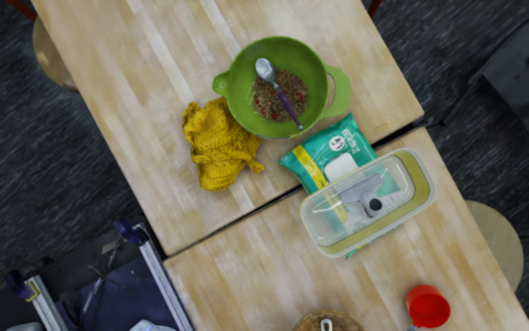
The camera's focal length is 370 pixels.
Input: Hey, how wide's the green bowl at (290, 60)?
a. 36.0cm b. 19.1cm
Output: b. 19.1cm
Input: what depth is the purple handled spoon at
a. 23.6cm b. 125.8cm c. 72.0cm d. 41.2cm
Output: c. 72.0cm
